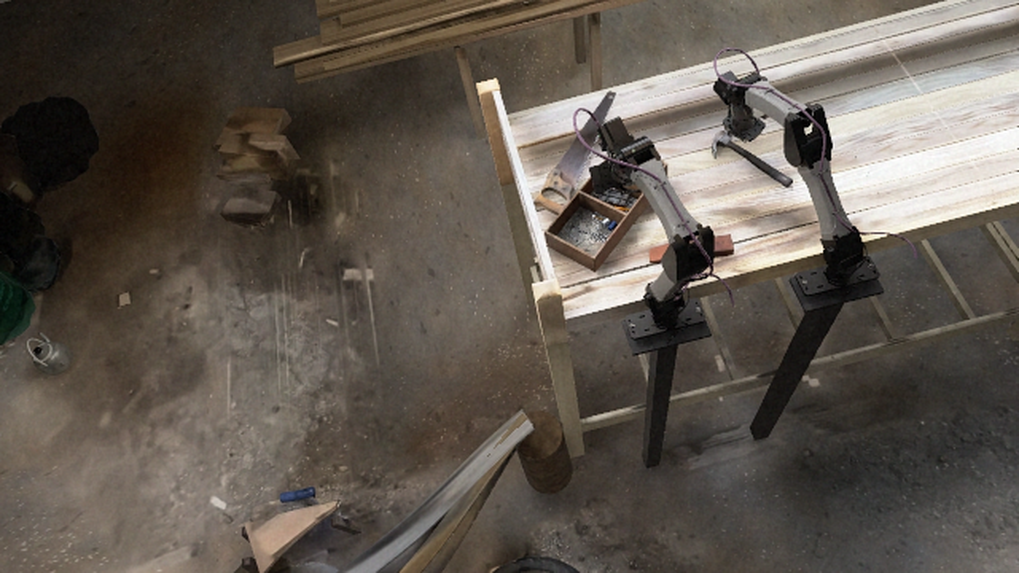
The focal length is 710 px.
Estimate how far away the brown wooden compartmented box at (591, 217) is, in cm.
204.1
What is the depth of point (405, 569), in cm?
245.1
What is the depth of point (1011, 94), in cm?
209.1
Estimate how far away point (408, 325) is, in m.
3.387
